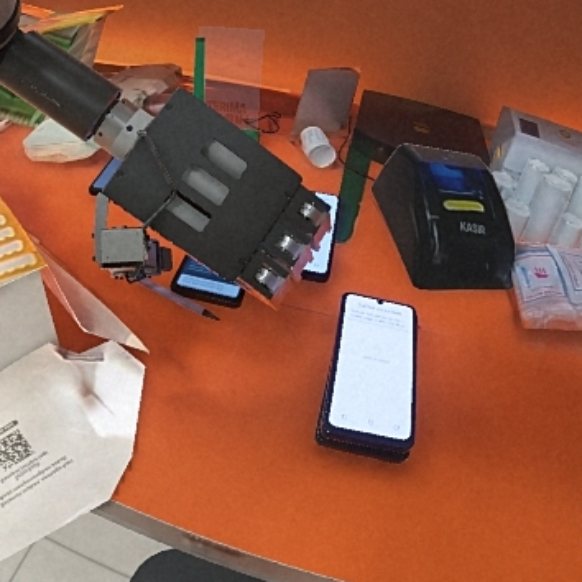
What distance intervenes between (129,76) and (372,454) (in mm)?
790

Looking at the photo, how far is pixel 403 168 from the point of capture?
59.1 centimetres

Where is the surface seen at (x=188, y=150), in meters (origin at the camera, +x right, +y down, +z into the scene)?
(-0.075, -0.104, 0.361)

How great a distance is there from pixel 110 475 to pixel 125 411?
6.0 cm

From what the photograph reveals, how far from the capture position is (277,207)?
0.389 meters

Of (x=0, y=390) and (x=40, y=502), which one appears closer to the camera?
(x=40, y=502)

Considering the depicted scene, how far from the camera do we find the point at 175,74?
86.7cm

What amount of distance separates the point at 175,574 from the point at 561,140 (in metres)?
0.851

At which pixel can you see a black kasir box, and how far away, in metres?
(424, 216), 0.550 metres

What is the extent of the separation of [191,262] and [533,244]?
1.369ft

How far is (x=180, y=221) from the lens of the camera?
36.6 centimetres

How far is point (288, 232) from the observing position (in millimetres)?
395

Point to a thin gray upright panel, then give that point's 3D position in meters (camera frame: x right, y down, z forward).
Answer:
(316, 107), at (0.044, -0.284, 0.758)

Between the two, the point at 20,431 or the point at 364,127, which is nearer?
the point at 20,431

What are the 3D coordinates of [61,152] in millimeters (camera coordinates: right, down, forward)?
(-310, -190, 625)

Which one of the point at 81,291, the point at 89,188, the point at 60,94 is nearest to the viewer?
the point at 60,94

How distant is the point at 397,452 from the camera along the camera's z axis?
0.387 metres

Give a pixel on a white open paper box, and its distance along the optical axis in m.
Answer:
[53,467], 0.345 m

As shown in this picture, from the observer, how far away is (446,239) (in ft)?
1.774

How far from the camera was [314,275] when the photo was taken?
53.8 cm
